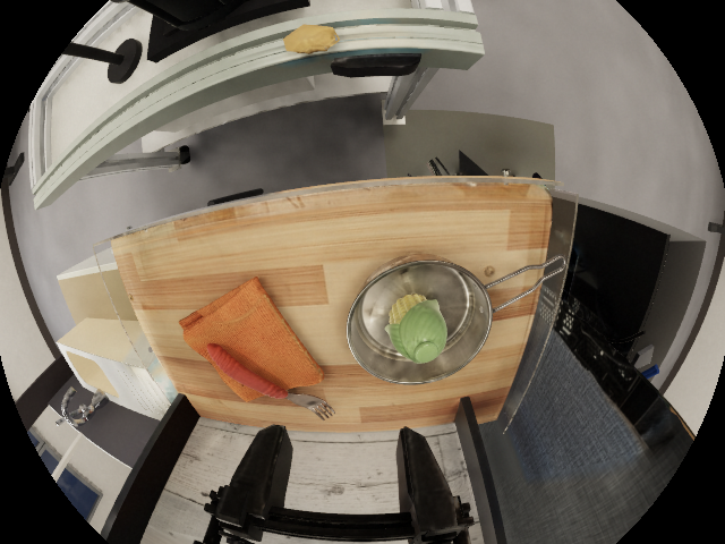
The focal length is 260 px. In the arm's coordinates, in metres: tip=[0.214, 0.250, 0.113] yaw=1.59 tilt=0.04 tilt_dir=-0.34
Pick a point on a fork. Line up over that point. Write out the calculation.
Fork: at (312, 401)
Spot straight below the gripper: (351, 324)
Gap right in the image ≈ -0.040 m
Gap up in the image ≈ -0.091 m
Image right, in the arm's axes = (cos(yaw), sin(yaw)) = (cos(1.59), sin(1.59)) = (-0.019, 1.000)
Image up, in the arm's axes = (-sin(yaw), cos(yaw)) = (-1.000, -0.019)
Move = gap right × image right + gap up × image up = -0.040 × (-0.019, 1.000) + (-0.091) × (-1.000, -0.019) = (0.092, -0.038) m
New position = tip + move = (0.214, 0.250) + (0.092, -0.038) = (0.306, 0.212) m
Distance to move = √(0.092² + (-0.038)²) = 0.100 m
Lined up before moving (within 0.02 m)? 0.100 ≥ 0.02, so no
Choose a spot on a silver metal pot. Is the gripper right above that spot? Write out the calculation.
Silver metal pot: at (469, 337)
Spot straight below the gripper: (351, 324)
Gap right in the image ≈ 0.087 m
Gap up in the image ≈ -0.004 m
Image right, in the arm's axes = (cos(yaw), sin(yaw)) = (cos(1.59), sin(1.59)) = (-0.019, 1.000)
Image up, in the arm's axes = (-sin(yaw), cos(yaw)) = (-1.000, -0.019)
Move = gap right × image right + gap up × image up = 0.087 × (-0.019, 1.000) + (-0.004) × (-1.000, -0.019) = (0.002, 0.087) m
New position = tip + move = (0.214, 0.250) + (0.002, 0.087) = (0.216, 0.337) m
Distance to move = √(0.002² + 0.087²) = 0.087 m
Lined up (within 0.02 m)? 0.087 ≥ 0.02, so no
